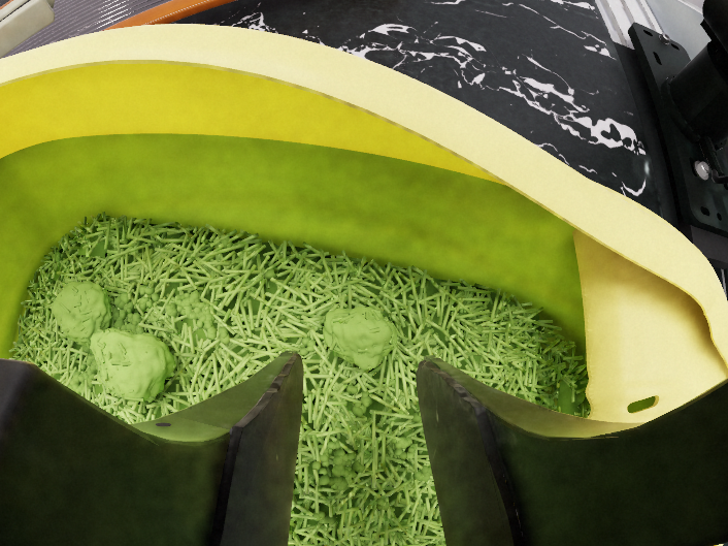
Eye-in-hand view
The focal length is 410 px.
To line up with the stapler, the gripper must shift left.
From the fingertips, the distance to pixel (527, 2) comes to 33 cm.
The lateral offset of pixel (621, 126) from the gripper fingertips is 19 cm to the right.
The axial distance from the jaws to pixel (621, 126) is 17 cm.
